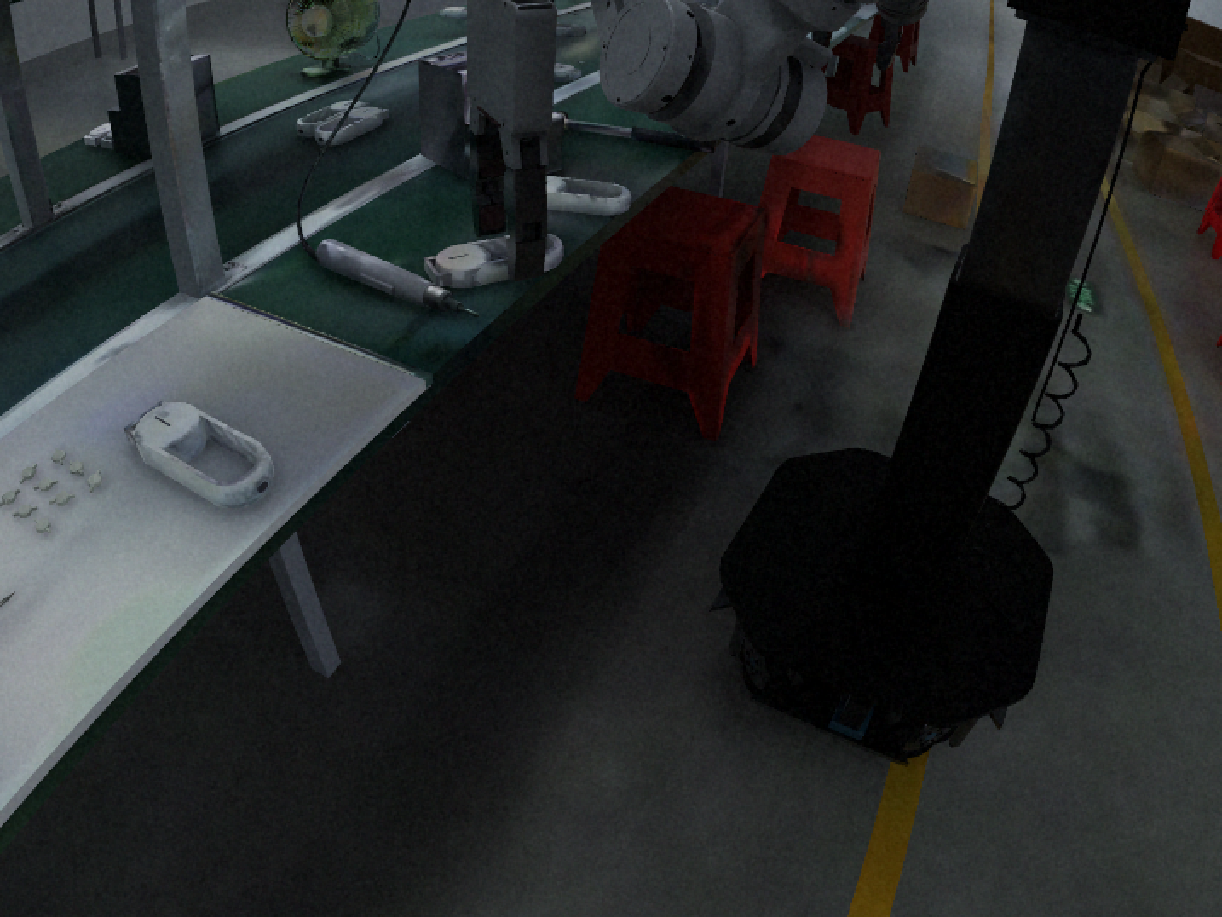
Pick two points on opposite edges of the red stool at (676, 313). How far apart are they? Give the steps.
Real size ≈ 45.8 cm
Endpoints: (663, 385), (698, 192)
Apparent size = √((698 − 663)² + (385 − 192)²) = 196 px
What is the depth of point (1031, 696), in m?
1.326
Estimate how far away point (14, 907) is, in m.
0.773
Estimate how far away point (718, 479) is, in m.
1.741
